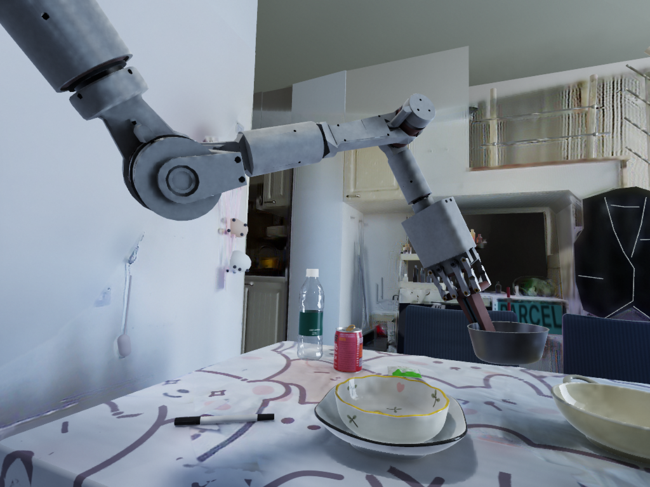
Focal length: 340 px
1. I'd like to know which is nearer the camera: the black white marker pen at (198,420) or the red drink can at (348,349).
The black white marker pen.
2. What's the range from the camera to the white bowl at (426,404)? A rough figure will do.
0.49 meters.
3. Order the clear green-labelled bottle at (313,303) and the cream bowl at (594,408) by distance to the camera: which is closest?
The cream bowl.
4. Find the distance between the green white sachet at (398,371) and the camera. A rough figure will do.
0.73 meters.
